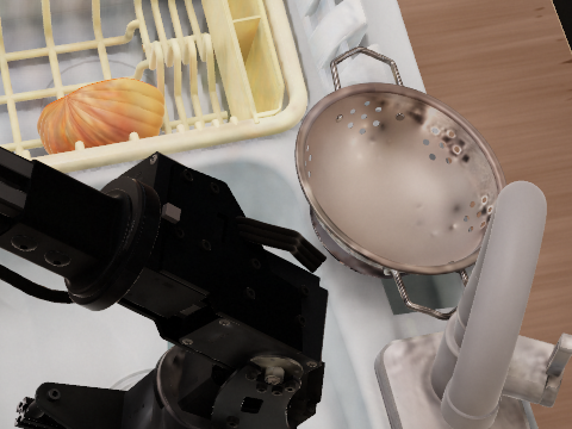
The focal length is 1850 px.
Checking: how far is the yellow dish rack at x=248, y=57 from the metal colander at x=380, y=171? 106 millimetres
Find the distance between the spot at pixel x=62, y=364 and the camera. 869 millimetres
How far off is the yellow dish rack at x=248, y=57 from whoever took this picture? 920 millimetres
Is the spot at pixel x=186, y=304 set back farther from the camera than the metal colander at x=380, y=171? Nope
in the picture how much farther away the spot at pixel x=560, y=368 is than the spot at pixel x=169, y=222 114 millimetres
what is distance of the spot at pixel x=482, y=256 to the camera 710 millimetres
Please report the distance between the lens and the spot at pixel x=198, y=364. 709 millimetres
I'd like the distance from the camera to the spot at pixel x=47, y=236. 615 millimetres
